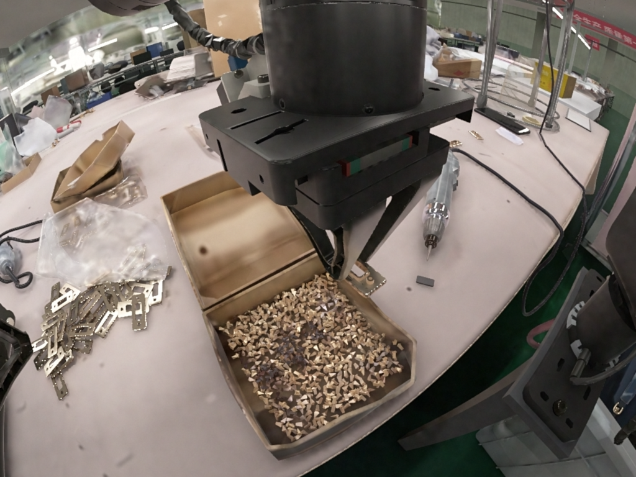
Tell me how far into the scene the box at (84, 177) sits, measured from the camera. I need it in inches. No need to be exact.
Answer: 13 inches
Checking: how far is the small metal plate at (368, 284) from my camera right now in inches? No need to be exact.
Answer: 6 inches
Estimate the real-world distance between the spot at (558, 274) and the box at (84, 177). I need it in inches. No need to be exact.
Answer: 73 inches
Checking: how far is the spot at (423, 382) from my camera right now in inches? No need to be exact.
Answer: 7 inches
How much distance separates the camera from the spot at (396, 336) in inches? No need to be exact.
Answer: 8 inches
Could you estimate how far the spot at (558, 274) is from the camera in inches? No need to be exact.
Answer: 44 inches
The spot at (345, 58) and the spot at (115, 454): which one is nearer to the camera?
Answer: the spot at (345, 58)
